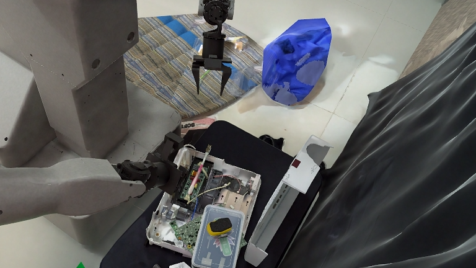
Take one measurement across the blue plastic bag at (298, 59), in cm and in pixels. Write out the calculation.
True size ~ 28.2 cm
Edge pixels: (263, 53), (325, 65)
Size in the image = sqrt((325 - 263)**2 + (65 - 53)**2) = 63 px
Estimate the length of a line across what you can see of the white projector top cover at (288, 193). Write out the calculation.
True size ~ 37.8 cm
Edge pixels: (247, 261), (322, 139)
Size in the image = sqrt((322 - 247)**2 + (261 - 139)**2) = 143 px
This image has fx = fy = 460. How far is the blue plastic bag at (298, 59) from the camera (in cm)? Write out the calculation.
Distance from the camera = focal length * true size / size in the image = 460 * 28.2 / 63 = 205.9 cm
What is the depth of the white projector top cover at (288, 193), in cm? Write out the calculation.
Distance from the camera = focal length * true size / size in the image = 460 * 37.8 / 143 = 121.6 cm
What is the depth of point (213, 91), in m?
1.97
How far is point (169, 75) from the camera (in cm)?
199.0
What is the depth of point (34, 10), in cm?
97.6
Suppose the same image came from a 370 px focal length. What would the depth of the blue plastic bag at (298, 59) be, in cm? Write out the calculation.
Distance from the camera = focal length * true size / size in the image = 370 * 28.2 / 63 = 165.6 cm
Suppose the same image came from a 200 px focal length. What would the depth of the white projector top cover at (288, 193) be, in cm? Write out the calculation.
Distance from the camera = focal length * true size / size in the image = 200 * 37.8 / 143 = 52.9 cm
